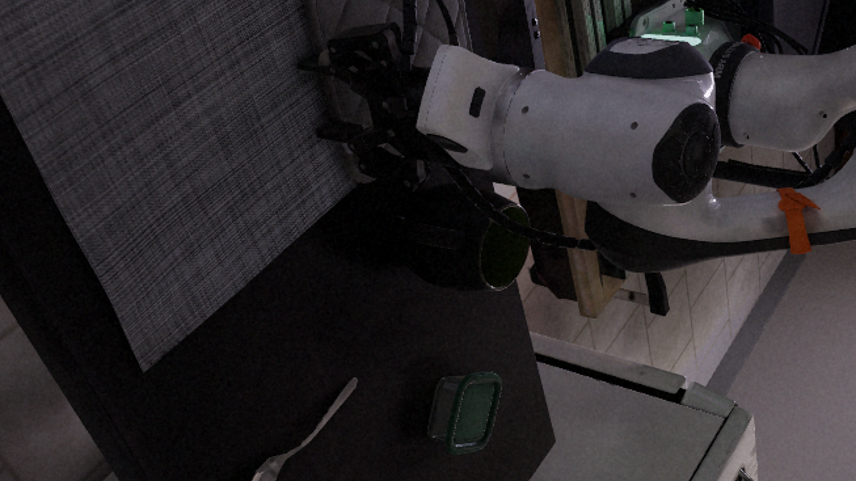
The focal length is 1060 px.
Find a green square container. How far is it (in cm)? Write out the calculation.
Location: (464, 426)
Opposite edges: (454, 454), (472, 373)
Apparent span = √((472 - 454)² + (454 - 373)²) = 83 px
True span ≈ 9.1 cm
Distance from the camera = focal length × true span / apparent span = 1060 × 9.1 / 83 = 116.2 cm
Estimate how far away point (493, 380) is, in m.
1.19
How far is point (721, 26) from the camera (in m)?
1.32
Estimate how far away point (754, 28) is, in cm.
129.1
